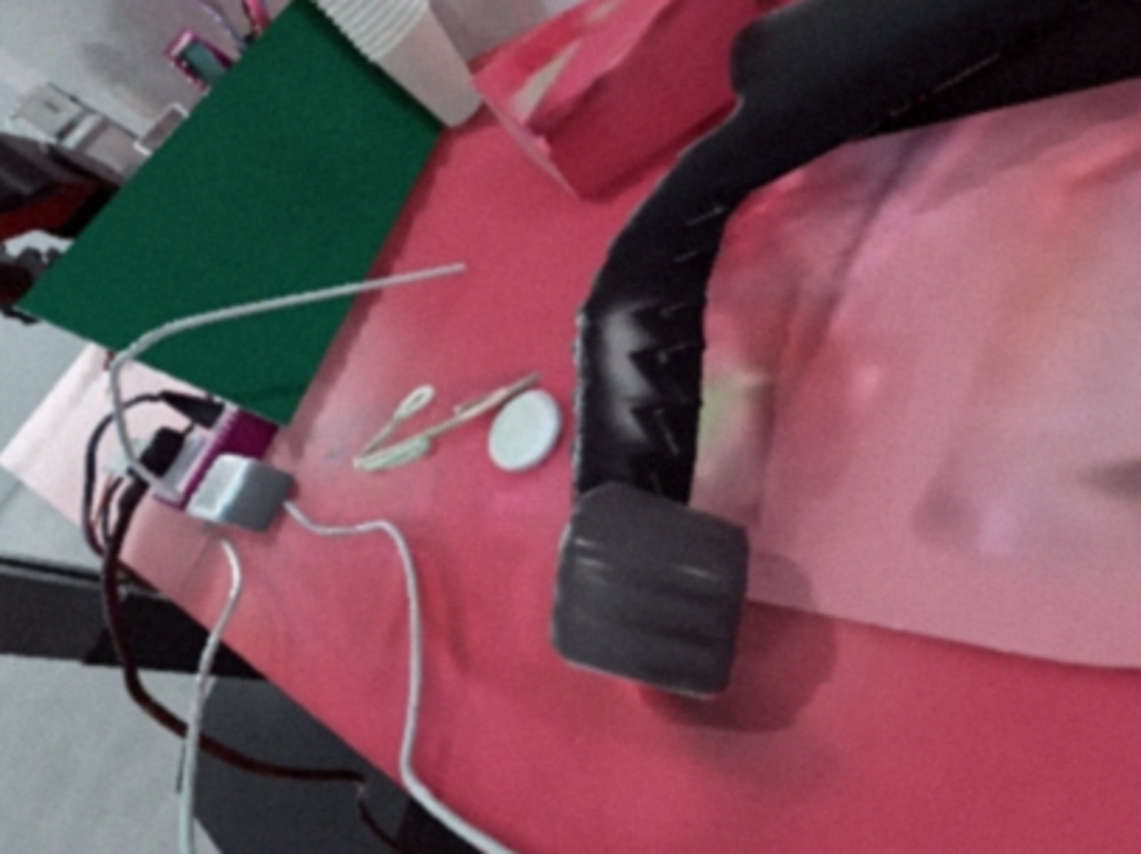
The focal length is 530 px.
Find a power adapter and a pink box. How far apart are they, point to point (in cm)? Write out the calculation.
Power adapter: at (251, 487), depth: about 31.6 cm
Pink box: at (650, 23), depth: about 26.3 cm
Difference in the image plane: about 33.8 cm
Depth difference = 31.6 - 26.3 = 5.3 cm
Distance = sqrt(difference in the image plane^2 + depth difference^2) = sqrt(33.8^2 + 5.3^2) = 34.2 cm
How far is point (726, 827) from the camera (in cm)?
13.6
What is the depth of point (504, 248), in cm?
34.9
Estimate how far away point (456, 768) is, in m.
0.183
